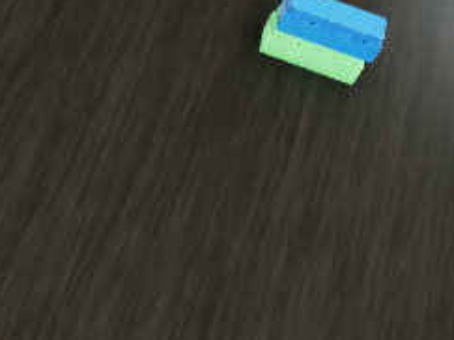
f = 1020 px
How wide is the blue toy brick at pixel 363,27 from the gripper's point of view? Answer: My estimate is 2.5 cm.
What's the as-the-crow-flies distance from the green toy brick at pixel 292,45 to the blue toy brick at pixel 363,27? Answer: Roughly 3.9 cm.
